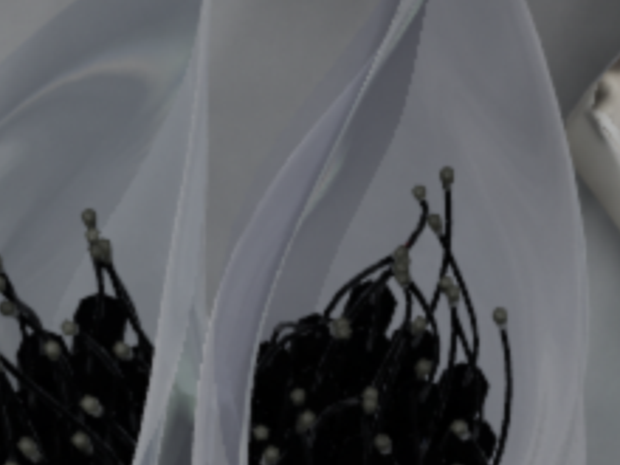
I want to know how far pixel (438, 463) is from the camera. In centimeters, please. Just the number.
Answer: 36.0
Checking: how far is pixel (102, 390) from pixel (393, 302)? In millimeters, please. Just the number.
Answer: 55
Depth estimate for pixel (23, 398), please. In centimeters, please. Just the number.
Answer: 35.1
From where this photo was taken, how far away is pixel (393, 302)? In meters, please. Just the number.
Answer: 0.371
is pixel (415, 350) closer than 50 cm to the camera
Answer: Yes.
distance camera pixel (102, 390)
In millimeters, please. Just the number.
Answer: 354
